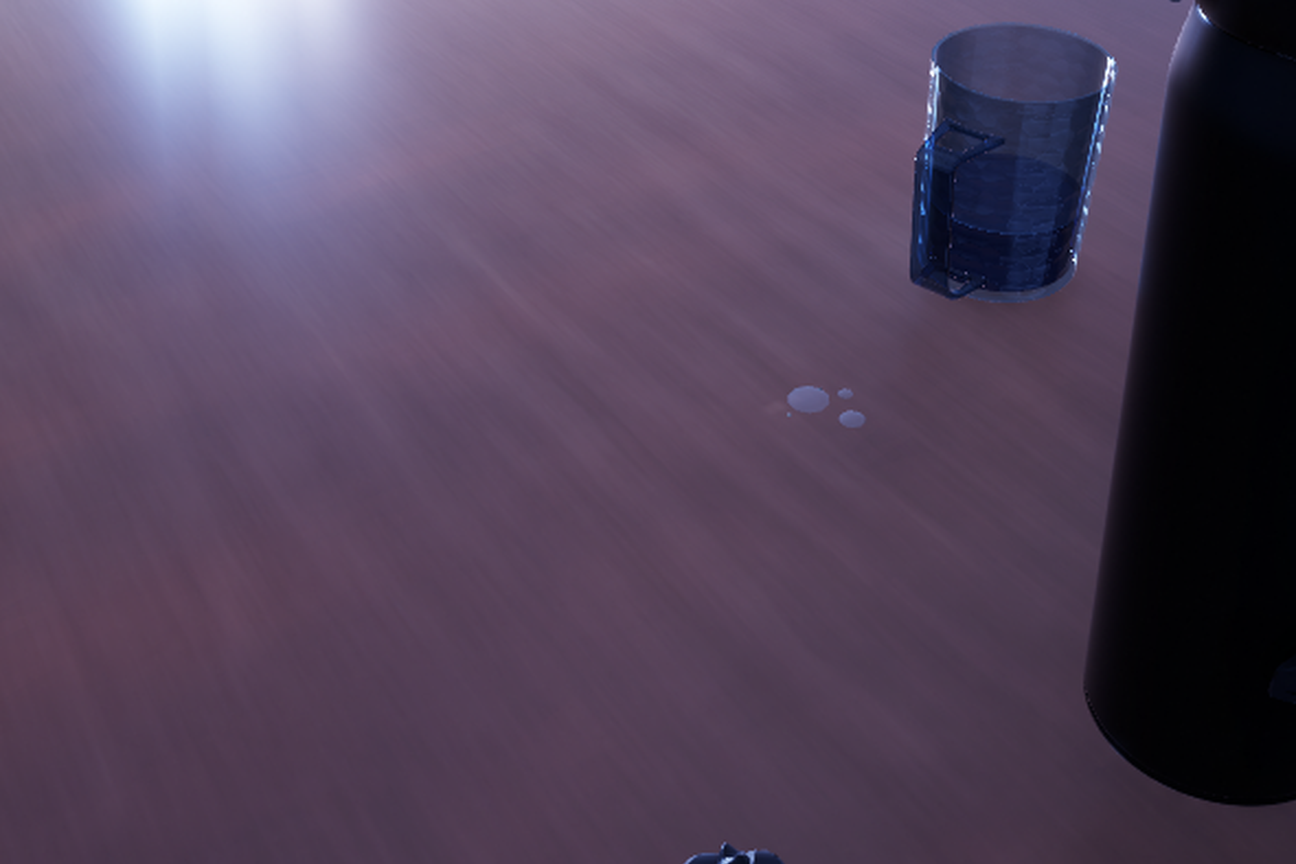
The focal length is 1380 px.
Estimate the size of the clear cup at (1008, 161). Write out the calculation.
Physical size ~ 12.1 cm
Edge pixels: (987, 300), (1030, 24)
Size in pixels = sqrt((1030 - 987)**2 + (300 - 24)**2) = 279 px
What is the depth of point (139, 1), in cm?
83.4
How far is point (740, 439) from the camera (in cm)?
52.3
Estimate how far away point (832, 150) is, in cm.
70.3
